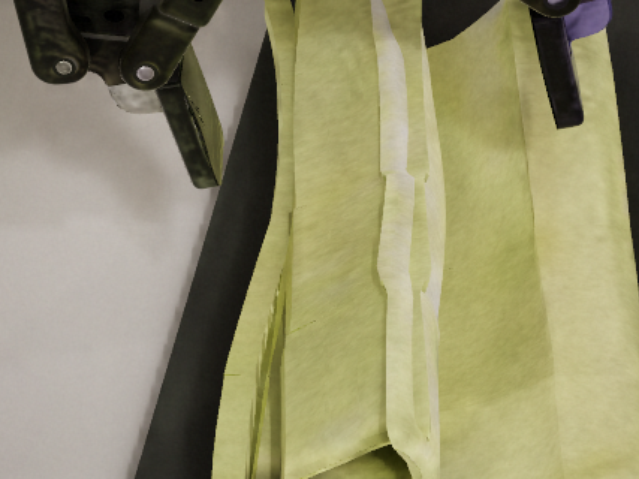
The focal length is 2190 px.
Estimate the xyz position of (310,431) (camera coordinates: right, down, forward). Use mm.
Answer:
(-2, 44, 502)

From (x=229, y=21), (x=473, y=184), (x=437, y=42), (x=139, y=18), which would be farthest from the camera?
(x=229, y=21)

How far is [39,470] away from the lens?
1.994 ft

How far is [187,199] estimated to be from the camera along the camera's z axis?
2.204 ft

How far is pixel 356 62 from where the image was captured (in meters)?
0.606

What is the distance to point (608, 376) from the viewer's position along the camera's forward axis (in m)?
0.542

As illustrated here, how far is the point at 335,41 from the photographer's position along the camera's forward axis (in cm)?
61.6

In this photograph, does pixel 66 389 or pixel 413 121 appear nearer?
pixel 413 121

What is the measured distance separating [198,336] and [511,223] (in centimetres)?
9.2

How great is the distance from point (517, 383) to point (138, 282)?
148mm

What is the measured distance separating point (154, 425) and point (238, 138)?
4.36 inches

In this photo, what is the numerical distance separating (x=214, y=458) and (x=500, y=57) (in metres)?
0.163

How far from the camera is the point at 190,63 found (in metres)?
0.544

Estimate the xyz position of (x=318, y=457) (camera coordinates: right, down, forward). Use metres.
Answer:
(0.000, 0.049, 0.496)

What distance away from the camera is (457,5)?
0.679 meters

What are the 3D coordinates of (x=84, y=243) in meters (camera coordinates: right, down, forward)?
(-0.072, 0.001, 0.669)

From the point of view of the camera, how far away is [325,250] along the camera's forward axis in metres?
0.551

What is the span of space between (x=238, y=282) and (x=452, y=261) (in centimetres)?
6.4

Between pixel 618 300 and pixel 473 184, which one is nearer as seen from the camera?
pixel 618 300

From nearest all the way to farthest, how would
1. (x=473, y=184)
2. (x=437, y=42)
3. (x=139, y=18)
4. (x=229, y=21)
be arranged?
1. (x=139, y=18)
2. (x=473, y=184)
3. (x=437, y=42)
4. (x=229, y=21)

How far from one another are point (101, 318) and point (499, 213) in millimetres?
127

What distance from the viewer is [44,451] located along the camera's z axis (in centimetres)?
61.2

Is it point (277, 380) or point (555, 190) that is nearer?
point (277, 380)
